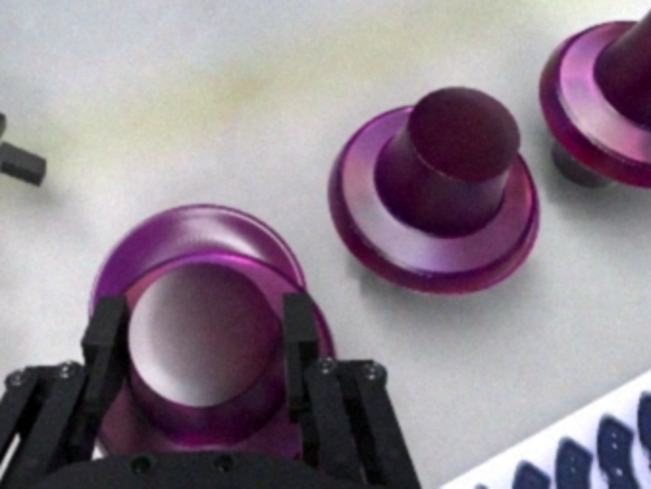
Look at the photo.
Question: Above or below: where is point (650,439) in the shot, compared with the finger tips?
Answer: below

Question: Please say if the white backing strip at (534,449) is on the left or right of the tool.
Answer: right

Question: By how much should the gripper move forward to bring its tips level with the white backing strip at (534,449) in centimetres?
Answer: 4.0

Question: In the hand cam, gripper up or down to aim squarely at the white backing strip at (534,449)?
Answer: down

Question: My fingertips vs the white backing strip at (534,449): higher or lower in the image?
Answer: higher

